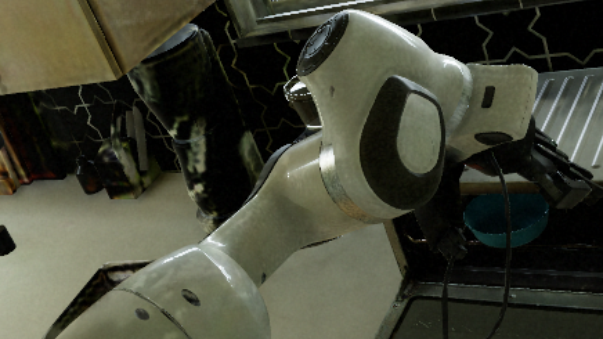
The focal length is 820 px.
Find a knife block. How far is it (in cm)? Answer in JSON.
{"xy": [132, 172], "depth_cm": 201.6}
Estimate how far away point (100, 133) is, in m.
2.144
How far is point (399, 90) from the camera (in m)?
0.667
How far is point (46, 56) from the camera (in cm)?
148.5
